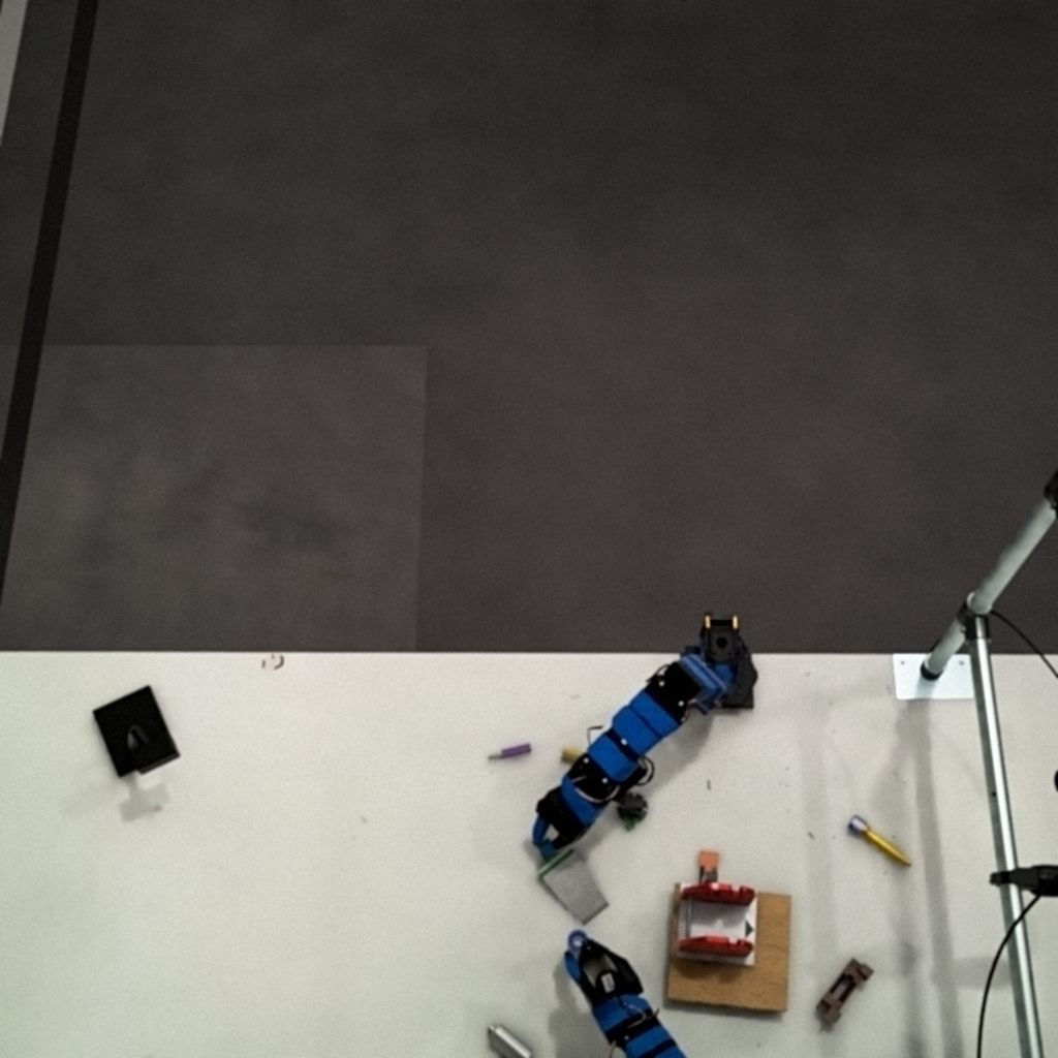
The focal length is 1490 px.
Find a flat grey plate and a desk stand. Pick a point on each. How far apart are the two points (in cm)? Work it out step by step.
Flat grey plate: pixel (573, 891), depth ≈ 194.8 cm
Desk stand: pixel (147, 729), depth ≈ 204.2 cm
Offset in the image plane ≈ 61.3 cm
Depth offset = 204.2 - 194.8 = 9.4 cm
Total distance = sqrt(offset in the image plane^2 + depth offset^2) = sqrt(61.3^2 + 9.4^2) = 62.0 cm
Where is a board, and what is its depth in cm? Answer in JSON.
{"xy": [775, 920], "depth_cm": 191.1}
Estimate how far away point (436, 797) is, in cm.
201.2
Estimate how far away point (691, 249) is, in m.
3.26
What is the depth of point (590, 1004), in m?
1.82
